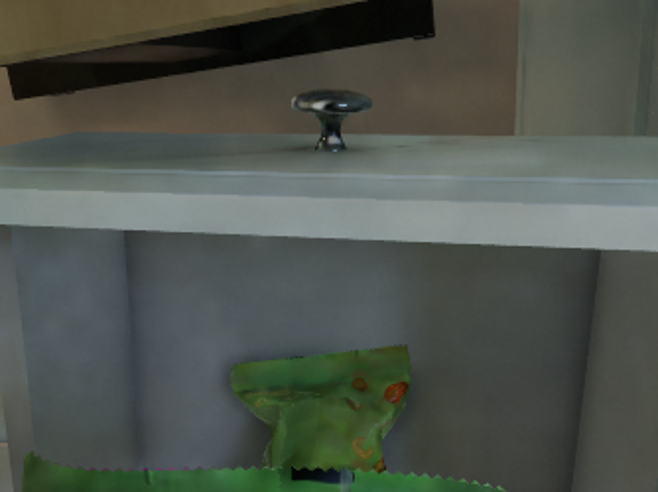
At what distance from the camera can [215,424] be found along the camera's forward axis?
13.89 inches

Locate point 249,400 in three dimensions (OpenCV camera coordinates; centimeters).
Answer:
(-3.9, 7.4, 32.6)

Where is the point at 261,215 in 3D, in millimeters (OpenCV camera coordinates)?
(-20, -9, 196)

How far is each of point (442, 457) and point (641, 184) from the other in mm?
193

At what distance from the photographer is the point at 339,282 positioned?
1.068 feet

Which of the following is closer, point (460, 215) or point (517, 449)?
point (460, 215)

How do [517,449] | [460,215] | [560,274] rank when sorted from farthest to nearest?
1. [517,449]
2. [560,274]
3. [460,215]

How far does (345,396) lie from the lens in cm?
32.3

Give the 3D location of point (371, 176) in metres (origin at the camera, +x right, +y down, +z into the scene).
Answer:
(0.012, -0.020, 0.201)

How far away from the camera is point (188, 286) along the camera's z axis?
13.22 inches

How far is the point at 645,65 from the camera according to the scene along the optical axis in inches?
15.59

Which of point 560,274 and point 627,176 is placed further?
point 560,274

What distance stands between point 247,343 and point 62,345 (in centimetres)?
9.5

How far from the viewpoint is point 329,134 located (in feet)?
0.854

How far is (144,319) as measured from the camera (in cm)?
34.3

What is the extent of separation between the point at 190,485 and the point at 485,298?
21.9 centimetres

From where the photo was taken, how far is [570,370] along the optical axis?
1.058 ft

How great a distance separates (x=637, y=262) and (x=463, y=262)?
0.076 m

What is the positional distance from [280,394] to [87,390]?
90 mm

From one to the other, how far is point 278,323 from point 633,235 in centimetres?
18.6

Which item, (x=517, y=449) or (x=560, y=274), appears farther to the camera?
(x=517, y=449)

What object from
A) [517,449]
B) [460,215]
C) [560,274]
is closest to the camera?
[460,215]

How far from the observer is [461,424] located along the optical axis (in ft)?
1.100
